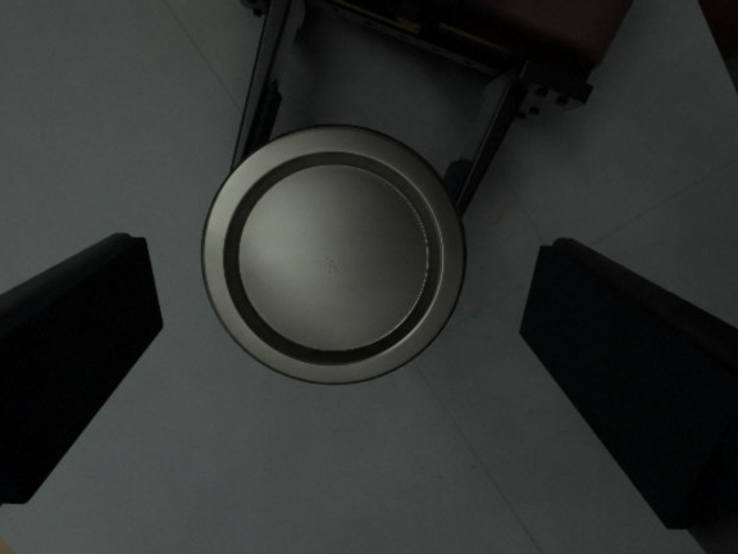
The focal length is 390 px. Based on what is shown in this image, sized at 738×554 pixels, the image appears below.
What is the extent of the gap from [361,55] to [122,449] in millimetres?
267

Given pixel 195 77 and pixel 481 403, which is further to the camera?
pixel 481 403

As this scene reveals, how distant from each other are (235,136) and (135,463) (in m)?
0.212

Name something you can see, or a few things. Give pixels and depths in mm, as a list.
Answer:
- silver metal jar lid (355, 217): 103 mm

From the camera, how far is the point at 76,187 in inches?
7.42

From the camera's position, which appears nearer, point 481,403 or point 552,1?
point 552,1

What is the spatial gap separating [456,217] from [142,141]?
17.1cm

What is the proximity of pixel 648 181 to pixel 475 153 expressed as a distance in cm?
11.3

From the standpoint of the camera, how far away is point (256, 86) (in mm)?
143

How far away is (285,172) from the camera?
97mm

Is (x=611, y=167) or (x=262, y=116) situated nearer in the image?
(x=262, y=116)

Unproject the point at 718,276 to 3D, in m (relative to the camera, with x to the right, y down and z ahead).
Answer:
(0.181, 0.000, 0.229)

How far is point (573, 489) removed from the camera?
25.7cm

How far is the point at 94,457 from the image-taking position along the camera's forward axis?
0.748 feet

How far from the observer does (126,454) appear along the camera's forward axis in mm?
229

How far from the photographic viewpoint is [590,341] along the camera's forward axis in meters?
0.065

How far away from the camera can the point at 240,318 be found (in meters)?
0.103

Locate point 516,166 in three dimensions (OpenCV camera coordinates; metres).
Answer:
(0.072, -0.056, 0.206)
